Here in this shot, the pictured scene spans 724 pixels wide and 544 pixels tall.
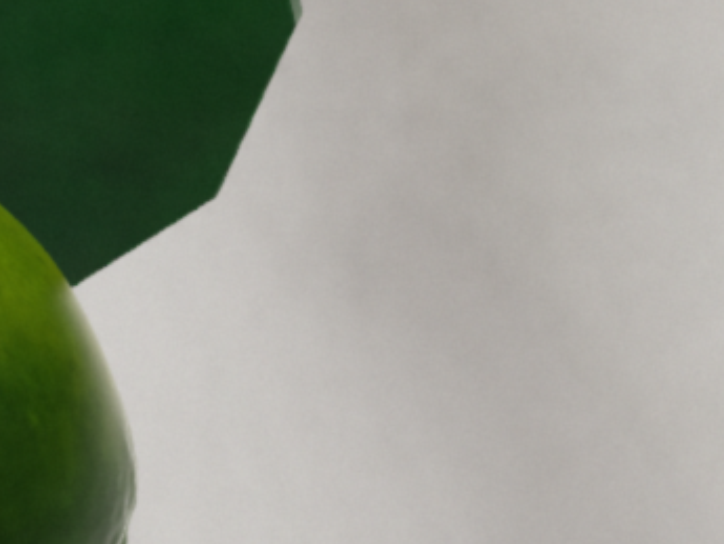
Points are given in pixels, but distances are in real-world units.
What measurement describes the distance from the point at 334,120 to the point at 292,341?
2.74 inches

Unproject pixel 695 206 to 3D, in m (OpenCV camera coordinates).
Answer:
(0.083, -0.016, 0.424)

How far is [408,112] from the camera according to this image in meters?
0.415

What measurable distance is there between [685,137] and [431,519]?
5.83 inches

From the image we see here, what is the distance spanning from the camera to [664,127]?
440 mm

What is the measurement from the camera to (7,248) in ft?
0.510

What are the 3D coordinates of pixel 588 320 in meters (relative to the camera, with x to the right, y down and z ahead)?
(0.051, 0.011, 0.388)

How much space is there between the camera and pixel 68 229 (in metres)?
0.206

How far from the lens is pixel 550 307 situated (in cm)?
38.7

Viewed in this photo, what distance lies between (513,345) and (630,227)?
0.179 feet

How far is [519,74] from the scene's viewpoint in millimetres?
437

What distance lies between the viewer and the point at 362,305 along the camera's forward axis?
1.216 ft

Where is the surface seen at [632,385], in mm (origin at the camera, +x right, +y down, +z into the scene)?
(60, 25, 379)

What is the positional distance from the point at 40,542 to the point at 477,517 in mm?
201

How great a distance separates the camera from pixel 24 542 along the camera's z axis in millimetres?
149

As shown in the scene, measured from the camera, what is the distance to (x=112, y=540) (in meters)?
0.165
